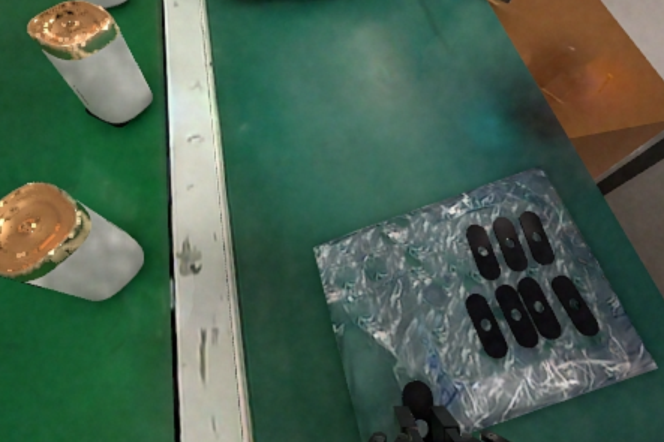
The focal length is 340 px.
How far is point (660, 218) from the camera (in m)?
0.32
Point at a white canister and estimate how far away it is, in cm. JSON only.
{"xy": [23, 246], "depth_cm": 18.2}
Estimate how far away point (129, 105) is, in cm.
29.0
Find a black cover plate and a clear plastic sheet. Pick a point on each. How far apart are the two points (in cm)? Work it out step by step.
Black cover plate: pixel (478, 240), depth ≈ 25.1 cm
Clear plastic sheet: pixel (409, 288), depth ≈ 23.9 cm
Offset across the image ≈ 6.2 cm
Depth offset = 25.1 − 23.9 = 1.2 cm
Total distance = √(offset across the image² + depth offset²) = √(6.2² + 1.2²) = 6.3 cm
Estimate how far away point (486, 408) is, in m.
0.21
